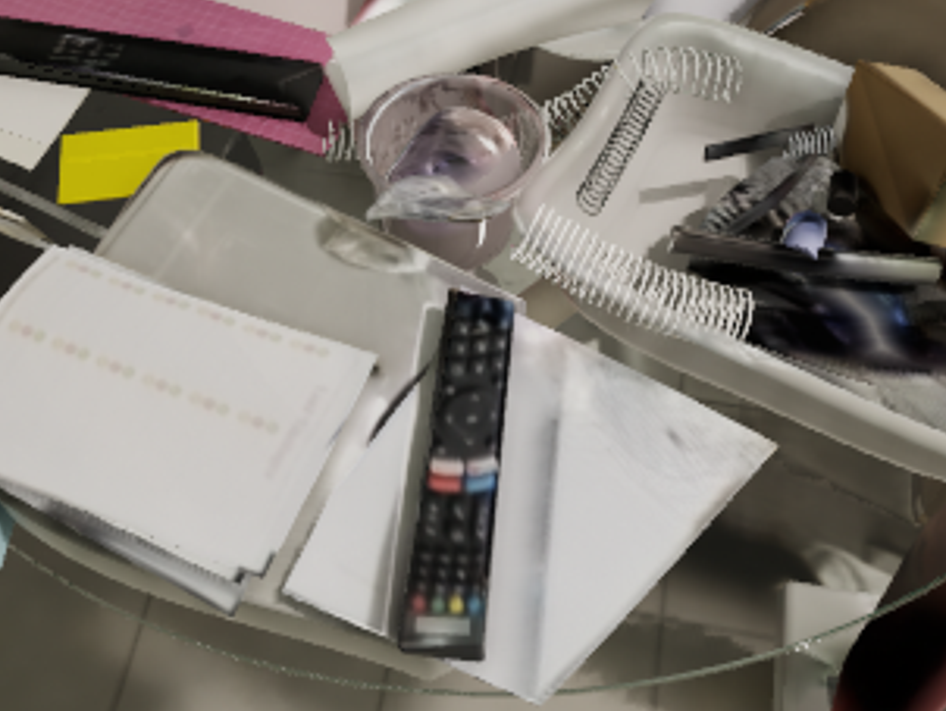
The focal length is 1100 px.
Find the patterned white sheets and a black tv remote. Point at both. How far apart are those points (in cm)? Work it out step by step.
Patterned white sheets: pixel (139, 427), depth ~ 57.7 cm
Black tv remote: pixel (474, 458), depth ~ 54.0 cm
Gap in the image plane ~ 17.3 cm
Depth gap = 57.7 - 54.0 = 3.7 cm
Total distance = sqrt(gap in the image plane**2 + depth gap**2) = sqrt(17.3**2 + 3.7**2) = 17.7 cm
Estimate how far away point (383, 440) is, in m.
0.58
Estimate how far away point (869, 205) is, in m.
0.63
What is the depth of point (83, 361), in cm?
60.1
